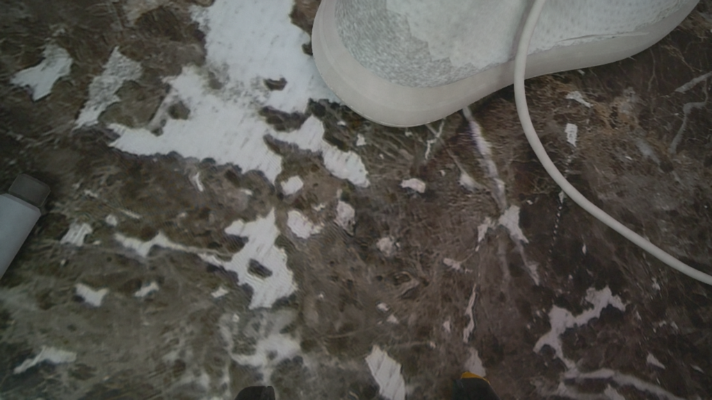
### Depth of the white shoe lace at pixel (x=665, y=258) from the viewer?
Roughly 269 millimetres from the viewpoint.

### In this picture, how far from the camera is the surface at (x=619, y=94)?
Around 288 millimetres.

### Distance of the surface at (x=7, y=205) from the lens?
About 201 millimetres from the camera.

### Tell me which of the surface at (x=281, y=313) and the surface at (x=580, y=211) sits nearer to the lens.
The nearer one is the surface at (x=281, y=313).

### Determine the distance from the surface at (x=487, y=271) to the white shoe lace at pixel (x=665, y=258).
They're about 90 millimetres apart.

